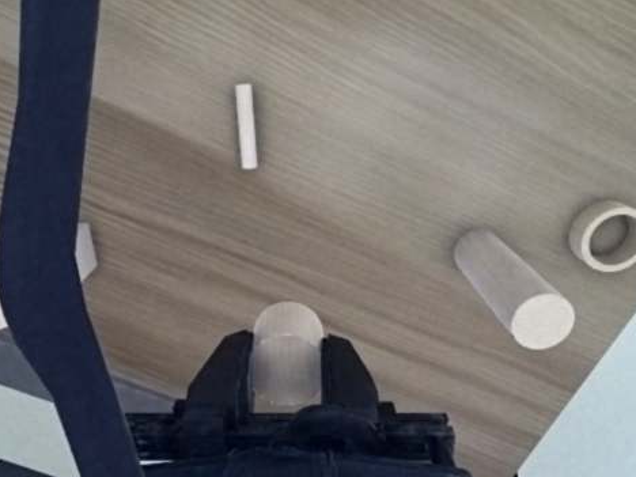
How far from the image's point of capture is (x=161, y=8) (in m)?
0.271

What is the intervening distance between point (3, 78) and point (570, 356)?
399 millimetres

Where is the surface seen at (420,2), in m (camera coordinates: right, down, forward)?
(0.056, -0.129, 0.276)

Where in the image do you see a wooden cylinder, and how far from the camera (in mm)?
(292, 325), 189 mm

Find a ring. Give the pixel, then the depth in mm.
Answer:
(579, 239), 314 mm

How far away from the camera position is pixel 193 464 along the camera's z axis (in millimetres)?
132

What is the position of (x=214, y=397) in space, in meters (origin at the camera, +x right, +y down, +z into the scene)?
(-0.031, 0.047, 0.150)

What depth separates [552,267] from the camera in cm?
33.4

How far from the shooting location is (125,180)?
302 millimetres

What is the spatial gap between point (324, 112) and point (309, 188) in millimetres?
46

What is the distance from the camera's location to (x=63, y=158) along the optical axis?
4.8cm

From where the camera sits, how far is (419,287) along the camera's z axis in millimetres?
335

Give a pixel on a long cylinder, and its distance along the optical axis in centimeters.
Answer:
[551,313], 24.1 centimeters

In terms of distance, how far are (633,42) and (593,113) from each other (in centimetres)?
4.2

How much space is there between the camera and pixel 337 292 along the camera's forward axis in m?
0.334

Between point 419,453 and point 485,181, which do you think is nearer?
point 419,453

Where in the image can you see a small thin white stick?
[246,131]

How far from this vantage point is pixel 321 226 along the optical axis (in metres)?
0.318

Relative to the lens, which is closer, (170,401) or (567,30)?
(567,30)

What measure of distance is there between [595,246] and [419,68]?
16.2cm

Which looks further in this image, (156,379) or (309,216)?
(156,379)
